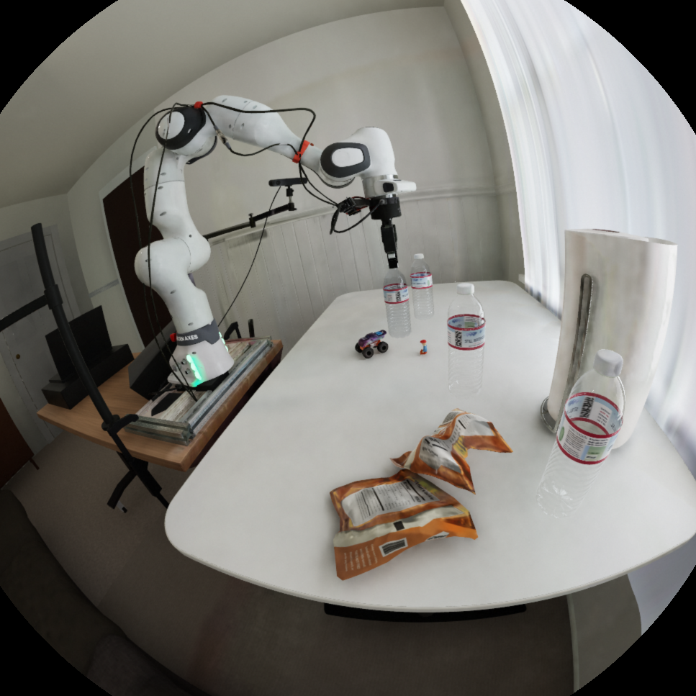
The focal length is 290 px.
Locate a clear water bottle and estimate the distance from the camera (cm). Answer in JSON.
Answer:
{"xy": [399, 284], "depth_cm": 68.5}

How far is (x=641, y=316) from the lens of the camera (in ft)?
0.620

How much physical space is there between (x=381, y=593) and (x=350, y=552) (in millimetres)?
56

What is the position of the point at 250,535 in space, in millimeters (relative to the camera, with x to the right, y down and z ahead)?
(-120, 234, 290)

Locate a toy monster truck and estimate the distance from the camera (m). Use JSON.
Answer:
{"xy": [374, 341], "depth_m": 0.681}

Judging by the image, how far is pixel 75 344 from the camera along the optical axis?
47.1 cm

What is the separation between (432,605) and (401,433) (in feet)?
0.871

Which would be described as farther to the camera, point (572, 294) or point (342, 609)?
point (342, 609)

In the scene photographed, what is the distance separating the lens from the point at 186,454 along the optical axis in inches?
20.35

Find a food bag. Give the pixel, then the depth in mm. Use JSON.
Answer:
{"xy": [445, 440], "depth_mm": 322}

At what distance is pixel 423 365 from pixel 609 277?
423 millimetres

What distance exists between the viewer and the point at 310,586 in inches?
8.77

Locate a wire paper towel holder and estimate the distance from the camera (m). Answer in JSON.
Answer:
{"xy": [581, 296], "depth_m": 0.247}

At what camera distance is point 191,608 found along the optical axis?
0.643 metres

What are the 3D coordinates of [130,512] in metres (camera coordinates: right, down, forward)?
(-1.201, 0.913, 1.074)

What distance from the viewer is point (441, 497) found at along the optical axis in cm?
28.4

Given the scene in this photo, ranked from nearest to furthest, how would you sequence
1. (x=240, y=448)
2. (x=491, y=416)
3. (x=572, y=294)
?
1. (x=572, y=294)
2. (x=491, y=416)
3. (x=240, y=448)

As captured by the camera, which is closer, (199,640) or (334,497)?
(334,497)

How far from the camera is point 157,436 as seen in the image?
1.828 feet

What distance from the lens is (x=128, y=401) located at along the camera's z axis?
755 millimetres

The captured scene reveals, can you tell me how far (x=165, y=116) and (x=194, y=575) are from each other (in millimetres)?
1514
